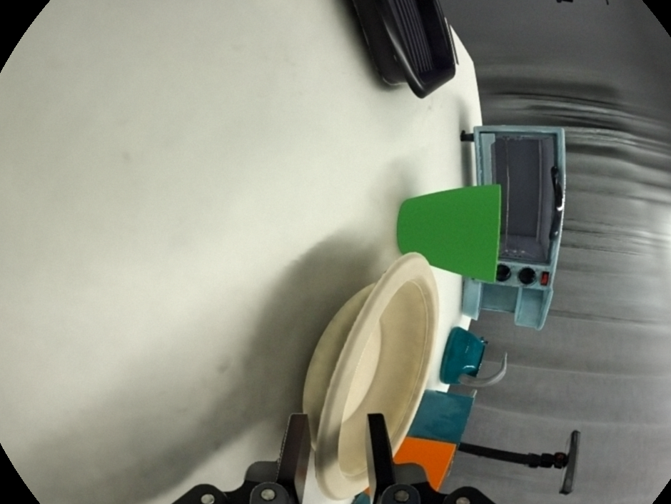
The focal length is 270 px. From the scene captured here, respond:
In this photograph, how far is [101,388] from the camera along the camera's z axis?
0.052m

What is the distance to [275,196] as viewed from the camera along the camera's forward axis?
0.108m

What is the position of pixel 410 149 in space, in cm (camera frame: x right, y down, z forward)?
(6.8, -9.5, 22.9)

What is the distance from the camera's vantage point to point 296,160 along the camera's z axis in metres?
0.116

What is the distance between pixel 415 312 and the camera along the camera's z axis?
0.197 metres

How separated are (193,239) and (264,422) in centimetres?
9.1

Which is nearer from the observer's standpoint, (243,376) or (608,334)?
(243,376)

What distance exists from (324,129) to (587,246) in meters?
1.811

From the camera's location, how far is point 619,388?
50.3 centimetres

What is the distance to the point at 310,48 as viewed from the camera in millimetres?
111

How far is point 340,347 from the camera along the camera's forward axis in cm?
11.0

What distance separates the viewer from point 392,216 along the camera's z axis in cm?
20.5

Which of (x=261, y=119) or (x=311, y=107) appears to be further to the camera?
(x=311, y=107)

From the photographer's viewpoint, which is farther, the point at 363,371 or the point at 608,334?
the point at 608,334

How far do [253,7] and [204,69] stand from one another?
4.3 centimetres

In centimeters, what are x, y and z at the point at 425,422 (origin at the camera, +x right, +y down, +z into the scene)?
(12.0, 23.1, 30.1)

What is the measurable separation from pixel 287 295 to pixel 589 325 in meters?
1.379
